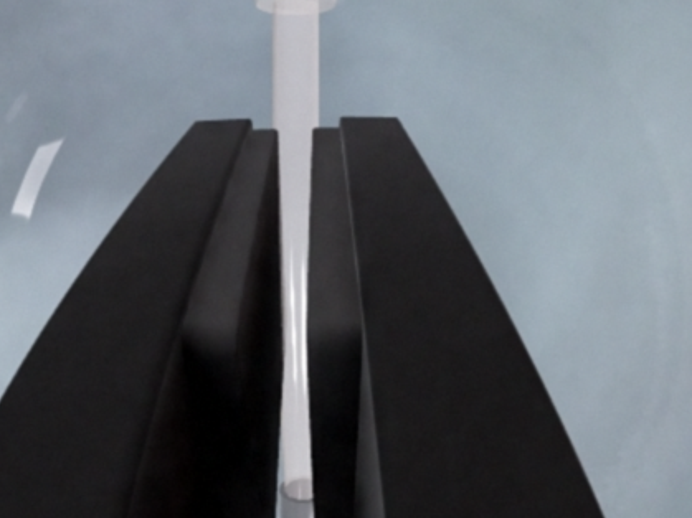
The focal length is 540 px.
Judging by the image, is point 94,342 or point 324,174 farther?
point 324,174

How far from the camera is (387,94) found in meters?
0.114

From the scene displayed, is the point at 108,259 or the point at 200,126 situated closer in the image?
the point at 108,259

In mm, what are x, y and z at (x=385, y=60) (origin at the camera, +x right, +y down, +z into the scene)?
(9, -43, 112)

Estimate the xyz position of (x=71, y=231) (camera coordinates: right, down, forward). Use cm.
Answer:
(-6.3, -0.7, 11.5)

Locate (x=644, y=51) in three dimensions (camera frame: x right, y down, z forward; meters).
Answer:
(0.055, -0.040, 0.086)

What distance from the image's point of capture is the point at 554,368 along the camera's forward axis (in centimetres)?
11.1

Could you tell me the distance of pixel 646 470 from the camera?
0.094 metres

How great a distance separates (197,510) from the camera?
2.8 centimetres

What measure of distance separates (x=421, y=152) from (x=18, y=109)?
0.089 m

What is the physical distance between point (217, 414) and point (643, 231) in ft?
0.325

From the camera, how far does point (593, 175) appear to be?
10.5 cm

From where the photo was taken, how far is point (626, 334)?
103 millimetres

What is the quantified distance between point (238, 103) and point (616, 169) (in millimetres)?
82

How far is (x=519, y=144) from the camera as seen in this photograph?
0.362 ft

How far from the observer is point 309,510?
65 millimetres

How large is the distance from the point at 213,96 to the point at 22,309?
0.066m

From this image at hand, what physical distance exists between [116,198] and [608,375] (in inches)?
4.57

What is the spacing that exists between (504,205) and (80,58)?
0.097 meters

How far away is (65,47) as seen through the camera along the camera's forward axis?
99 millimetres
